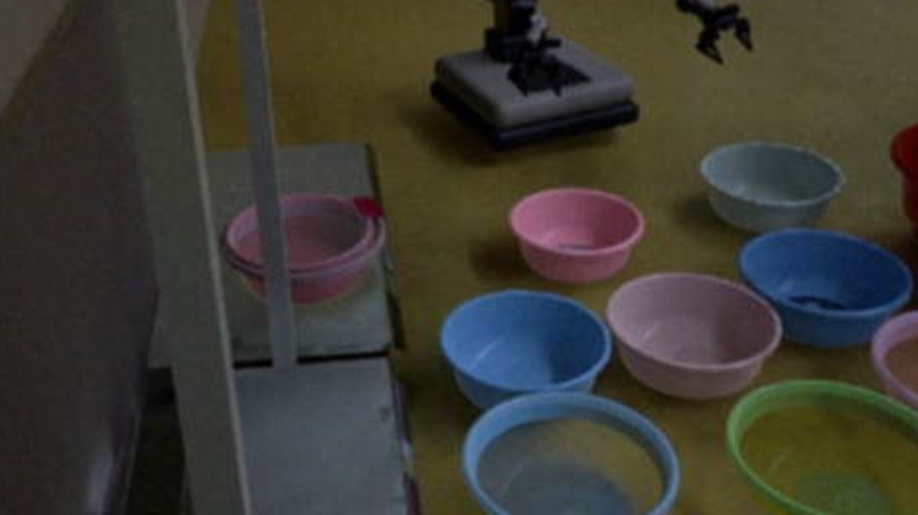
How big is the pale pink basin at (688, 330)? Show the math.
Physical size: about 32.9 cm
Opposite edges: (604, 318), (771, 351)
Size in pixels = sqrt((771 - 604)^2 + (351 - 318)^2) = 170 px
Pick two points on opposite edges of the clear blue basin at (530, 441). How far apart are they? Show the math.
Physical size: about 37.2 cm
Opposite edges: (466, 480), (672, 452)
Size in pixels = sqrt((672 - 466)^2 + (480 - 452)^2) = 208 px
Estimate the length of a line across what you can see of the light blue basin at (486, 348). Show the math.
Physical size: about 34.7 cm
Opposite edges: (444, 358), (608, 332)
Size in pixels = sqrt((608 - 444)^2 + (358 - 332)^2) = 166 px
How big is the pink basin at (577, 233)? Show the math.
Physical size: about 29.5 cm
Opposite edges: (515, 235), (641, 235)
Size in pixels = 641 - 515 = 126 px
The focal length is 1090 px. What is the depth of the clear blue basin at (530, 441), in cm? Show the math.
Depth = focal length * physical size / size in pixels = 1090 * 37.2 / 208 = 194.9 cm
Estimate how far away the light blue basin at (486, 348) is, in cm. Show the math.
Depth = focal length * physical size / size in pixels = 1090 * 34.7 / 166 = 227.8 cm
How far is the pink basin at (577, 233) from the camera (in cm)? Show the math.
Depth = focal length * physical size / size in pixels = 1090 * 29.5 / 126 = 255.2 cm
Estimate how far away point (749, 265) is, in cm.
249.6
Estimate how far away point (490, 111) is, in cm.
317.4
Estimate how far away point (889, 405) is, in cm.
199.9
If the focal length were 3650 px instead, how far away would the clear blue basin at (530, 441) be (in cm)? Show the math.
Depth = focal length * physical size / size in pixels = 3650 * 37.2 / 208 = 652.8 cm
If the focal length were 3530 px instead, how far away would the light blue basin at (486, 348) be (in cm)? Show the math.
Depth = focal length * physical size / size in pixels = 3530 * 34.7 / 166 = 737.9 cm
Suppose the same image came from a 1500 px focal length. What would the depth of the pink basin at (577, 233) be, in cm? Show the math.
Depth = focal length * physical size / size in pixels = 1500 * 29.5 / 126 = 351.2 cm
